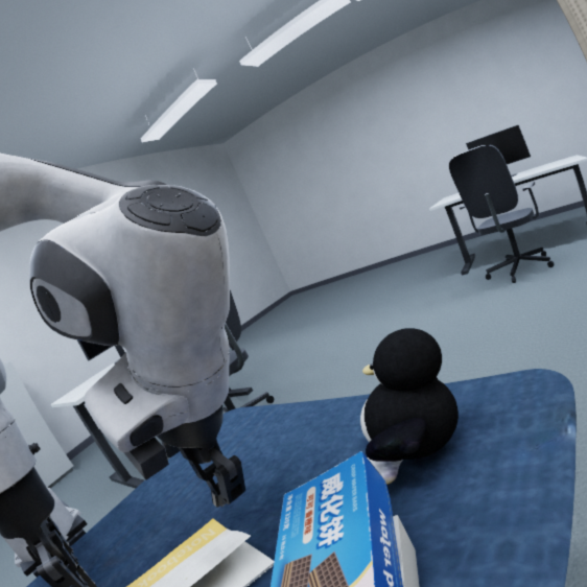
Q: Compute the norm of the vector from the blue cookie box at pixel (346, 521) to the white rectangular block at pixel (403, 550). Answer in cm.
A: The blue cookie box at pixel (346, 521) and the white rectangular block at pixel (403, 550) are 6.1 cm apart.
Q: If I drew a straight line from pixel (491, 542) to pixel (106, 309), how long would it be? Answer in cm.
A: Measured point to point, pixel (491, 542) and pixel (106, 309) are 36.0 cm apart.
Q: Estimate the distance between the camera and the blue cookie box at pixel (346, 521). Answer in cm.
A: The camera is separated from the blue cookie box at pixel (346, 521) by 24.8 cm.
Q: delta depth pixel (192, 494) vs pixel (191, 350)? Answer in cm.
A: Along the optical axis, pixel (192, 494) lies beyond pixel (191, 350) by 28.7 cm.
